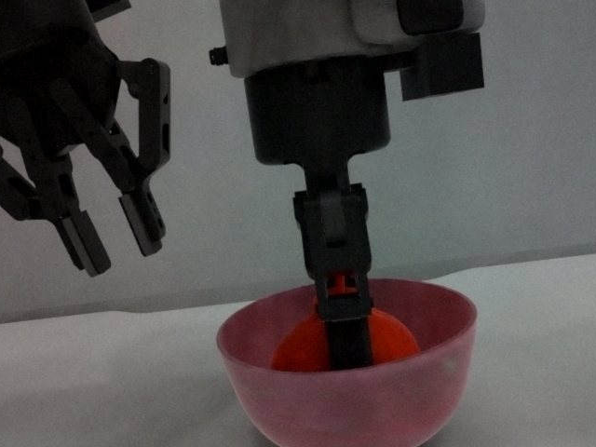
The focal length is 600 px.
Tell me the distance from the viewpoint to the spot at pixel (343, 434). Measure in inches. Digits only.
11.3
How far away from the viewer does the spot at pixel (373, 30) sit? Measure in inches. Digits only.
11.1
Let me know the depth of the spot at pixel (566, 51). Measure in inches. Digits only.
24.1
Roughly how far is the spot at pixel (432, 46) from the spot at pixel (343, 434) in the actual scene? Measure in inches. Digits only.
7.4
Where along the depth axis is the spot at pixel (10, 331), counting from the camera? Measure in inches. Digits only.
25.6
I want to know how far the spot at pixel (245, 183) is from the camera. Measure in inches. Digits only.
25.4
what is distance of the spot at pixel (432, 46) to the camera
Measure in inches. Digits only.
10.8
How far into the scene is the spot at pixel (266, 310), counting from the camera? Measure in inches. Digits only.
15.7
